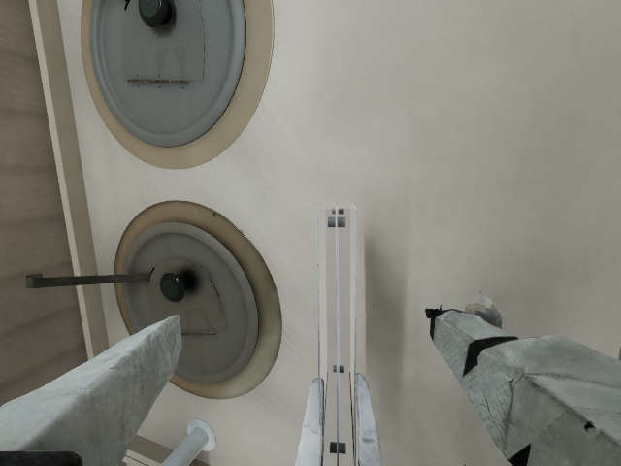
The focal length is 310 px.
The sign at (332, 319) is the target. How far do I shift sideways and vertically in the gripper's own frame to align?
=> To center the sign at (332, 319) on the tool axis, the gripper moves 1.2 centimeters to the right and 2.7 centimeters down.
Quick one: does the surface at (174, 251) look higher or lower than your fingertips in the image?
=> The surface at (174, 251) is higher in the image.
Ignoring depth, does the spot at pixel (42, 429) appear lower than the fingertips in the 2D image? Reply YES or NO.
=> YES.
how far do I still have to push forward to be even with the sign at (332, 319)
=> Depth-wise, along the approach, the sign at (332, 319) lies in front of the fingers by 6.5 centimeters.
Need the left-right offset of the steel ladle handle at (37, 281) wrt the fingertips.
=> Relative to the jaws, the side-to-side position of the steel ladle handle at (37, 281) is 34.2 centimeters to the left.
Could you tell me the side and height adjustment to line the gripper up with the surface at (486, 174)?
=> The end effector points straight at the surface at (486, 174) after shifting 16.2 centimeters to the right and 5.7 centimeters up.
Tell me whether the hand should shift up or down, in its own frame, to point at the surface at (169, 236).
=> For pointing at the surface at (169, 236), the required vertical shift in the gripper's frame is down.
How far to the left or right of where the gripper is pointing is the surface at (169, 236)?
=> The lateral offset of the surface at (169, 236) from the gripper fingertips is 20.1 centimeters to the left.
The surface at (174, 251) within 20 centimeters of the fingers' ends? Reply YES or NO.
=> NO.
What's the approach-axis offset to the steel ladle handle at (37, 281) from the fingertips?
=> Only counting the approach direction, the steel ladle handle at (37, 281) is forward of the fingertip plane by 27.1 centimeters.
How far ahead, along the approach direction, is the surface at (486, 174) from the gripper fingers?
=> The approach depth from the fingertips to the surface at (486, 174) is about 19.0 centimeters.
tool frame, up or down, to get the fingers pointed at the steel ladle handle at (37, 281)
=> In the tool frame, the vertical direction toward the steel ladle handle at (37, 281) is down.
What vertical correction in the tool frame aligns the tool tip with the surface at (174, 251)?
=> The up/down move of the end effector in its own frame that lines it up with the surface at (174, 251) is 4.8 centimeters down.
